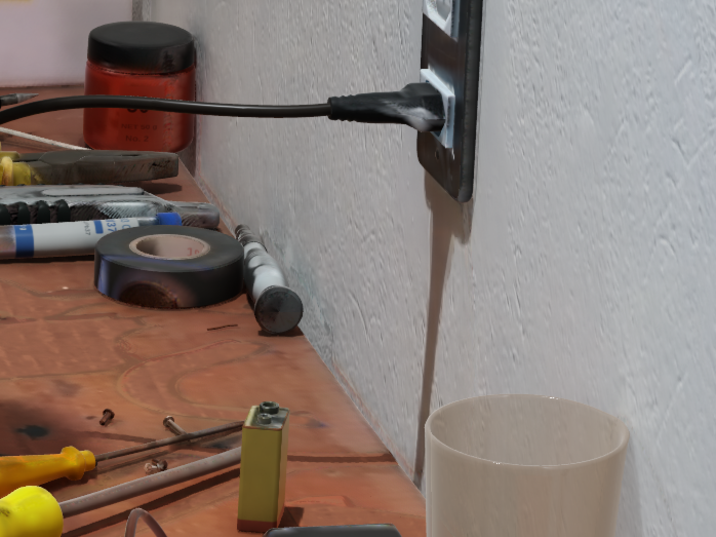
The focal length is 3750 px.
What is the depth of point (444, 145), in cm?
148.2
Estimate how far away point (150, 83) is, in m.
1.955
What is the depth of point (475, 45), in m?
1.455
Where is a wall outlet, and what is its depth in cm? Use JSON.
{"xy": [459, 58], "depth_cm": 146.6}
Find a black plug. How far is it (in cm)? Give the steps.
Location: (413, 97)
Edge pixels: (331, 107), (444, 107)
Apparent size = 444 − 331 = 113 px
Real size ≈ 4.4 cm
Distance from the camera = focal length × real size / apparent size = 3750 × 4.4 / 113 = 146.0 cm
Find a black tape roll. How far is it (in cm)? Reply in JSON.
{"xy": [193, 266], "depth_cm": 174.1}
